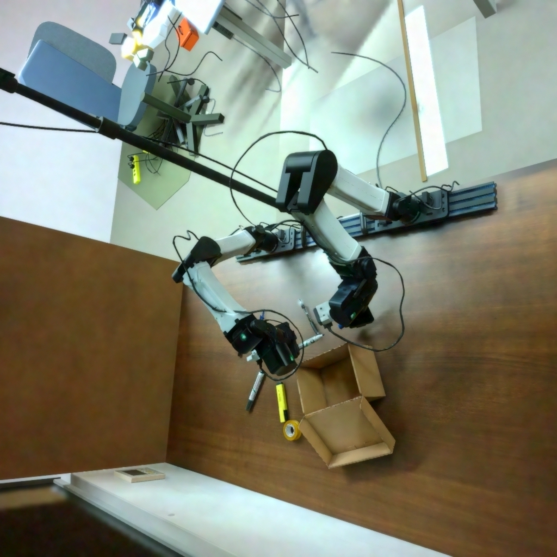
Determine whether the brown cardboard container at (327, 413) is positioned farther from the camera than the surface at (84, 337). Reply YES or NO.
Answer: NO
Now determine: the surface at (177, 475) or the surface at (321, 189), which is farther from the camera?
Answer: the surface at (177, 475)
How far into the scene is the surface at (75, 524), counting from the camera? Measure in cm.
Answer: ~114.0 cm
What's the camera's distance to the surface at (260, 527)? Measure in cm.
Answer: ~107.7 cm
